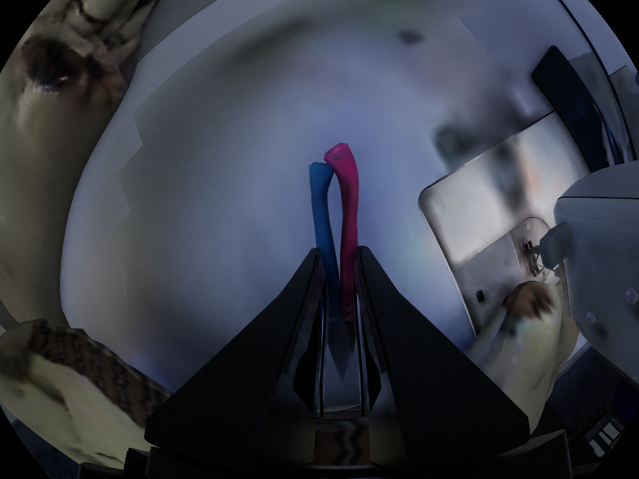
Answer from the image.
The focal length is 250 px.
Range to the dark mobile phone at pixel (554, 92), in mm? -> The dark mobile phone at pixel (554, 92) sits about 115 mm away.
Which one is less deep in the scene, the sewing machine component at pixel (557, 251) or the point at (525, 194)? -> It looks like the sewing machine component at pixel (557, 251) is nearer.
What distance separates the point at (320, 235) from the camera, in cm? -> I'd say 9.4 cm.
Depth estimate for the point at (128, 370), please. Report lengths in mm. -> 88 mm, roughly.
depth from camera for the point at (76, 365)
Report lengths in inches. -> Somewhere near 3.2 in.
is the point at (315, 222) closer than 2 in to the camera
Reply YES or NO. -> NO.
